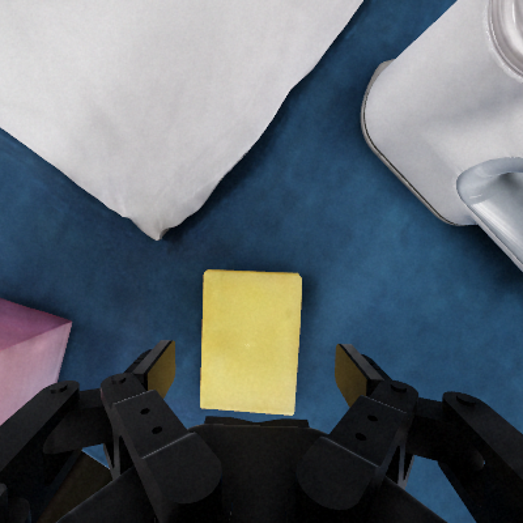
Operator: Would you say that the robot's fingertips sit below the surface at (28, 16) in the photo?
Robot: Yes.
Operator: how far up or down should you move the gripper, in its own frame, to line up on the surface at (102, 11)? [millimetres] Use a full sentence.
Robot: The TCP, moving up or down in the gripper's own frame to center on the surface at (102, 11), needs to go 218 mm up.
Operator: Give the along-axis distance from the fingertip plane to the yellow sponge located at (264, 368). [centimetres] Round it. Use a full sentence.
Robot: Along the tool axis, the yellow sponge located at (264, 368) sits beyond the tool tip by 3 cm.
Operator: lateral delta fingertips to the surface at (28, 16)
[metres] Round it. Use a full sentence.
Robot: Centering the tool tip on the surface at (28, 16) calls for a sideways translation of 0.15 m to the left.
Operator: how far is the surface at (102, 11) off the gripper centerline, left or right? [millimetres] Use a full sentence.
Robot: The left-right offset of the surface at (102, 11) with respect to the end effector is 104 mm to the left.
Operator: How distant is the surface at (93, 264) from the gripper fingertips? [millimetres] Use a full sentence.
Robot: Measured from the fingertips, the surface at (93, 264) is 147 mm away.
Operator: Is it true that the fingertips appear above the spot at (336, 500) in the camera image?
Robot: Yes.
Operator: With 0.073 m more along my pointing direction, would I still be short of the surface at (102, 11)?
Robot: no
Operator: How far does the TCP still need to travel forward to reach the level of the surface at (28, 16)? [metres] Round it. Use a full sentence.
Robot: Along where the gripper points, the separation between its tips and the surface at (28, 16) is 0.05 m.
